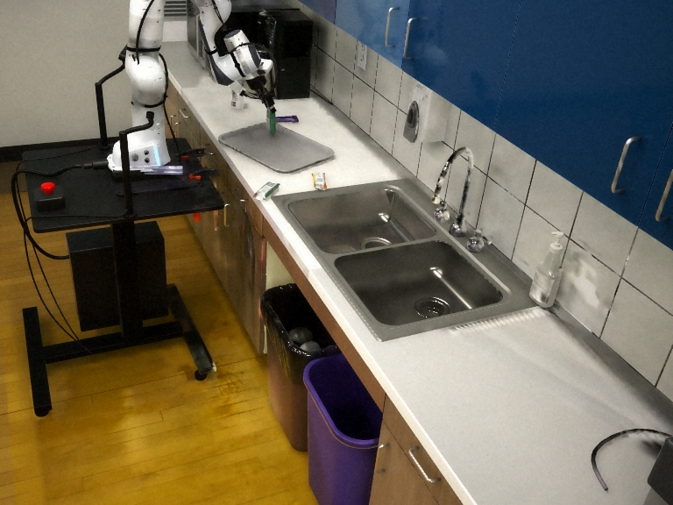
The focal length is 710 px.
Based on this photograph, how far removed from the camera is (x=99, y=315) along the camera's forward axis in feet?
9.486

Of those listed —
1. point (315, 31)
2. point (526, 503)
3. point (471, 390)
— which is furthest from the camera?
point (315, 31)

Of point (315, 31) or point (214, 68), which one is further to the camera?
point (315, 31)

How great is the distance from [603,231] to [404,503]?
872 mm

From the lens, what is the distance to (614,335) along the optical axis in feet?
6.105

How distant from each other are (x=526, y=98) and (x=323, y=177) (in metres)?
1.175

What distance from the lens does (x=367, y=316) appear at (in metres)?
1.916

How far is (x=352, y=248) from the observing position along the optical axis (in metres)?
2.459

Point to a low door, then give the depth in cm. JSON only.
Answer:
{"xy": [250, 268], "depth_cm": 280.8}

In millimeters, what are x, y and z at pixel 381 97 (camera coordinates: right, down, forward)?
(181, -620, 2836)

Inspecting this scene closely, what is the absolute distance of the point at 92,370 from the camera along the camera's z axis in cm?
287.5

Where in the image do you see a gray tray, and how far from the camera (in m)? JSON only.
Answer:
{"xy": [289, 160], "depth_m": 2.724}

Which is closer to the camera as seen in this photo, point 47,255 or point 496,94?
point 496,94

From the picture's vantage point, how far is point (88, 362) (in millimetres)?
2912

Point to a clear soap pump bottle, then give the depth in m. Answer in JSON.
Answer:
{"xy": [550, 270], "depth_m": 1.965}

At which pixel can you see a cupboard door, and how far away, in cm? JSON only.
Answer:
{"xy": [437, 39], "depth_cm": 175.0}

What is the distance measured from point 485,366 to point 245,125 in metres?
1.643

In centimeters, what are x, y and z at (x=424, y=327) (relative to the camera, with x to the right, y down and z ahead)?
(23.6, 20.0, 189.2)

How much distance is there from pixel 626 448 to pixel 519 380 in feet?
0.937

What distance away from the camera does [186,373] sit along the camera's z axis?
9.516 ft

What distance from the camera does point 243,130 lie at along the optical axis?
290.6cm
